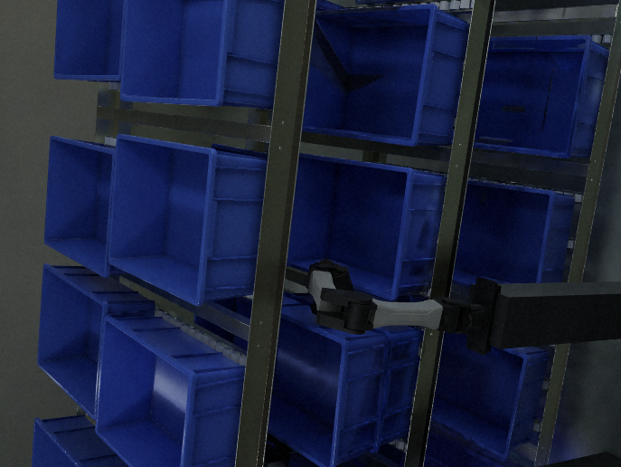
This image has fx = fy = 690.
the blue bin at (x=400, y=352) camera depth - 2.00 meters.
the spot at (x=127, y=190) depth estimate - 1.96 meters.
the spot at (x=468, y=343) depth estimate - 1.88 meters.
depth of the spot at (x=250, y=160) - 1.66 meters.
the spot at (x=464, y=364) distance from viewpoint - 2.62 meters.
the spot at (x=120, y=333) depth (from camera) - 2.03 meters.
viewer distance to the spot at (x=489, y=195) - 2.53 meters.
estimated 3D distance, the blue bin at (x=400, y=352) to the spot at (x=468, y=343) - 0.21 meters.
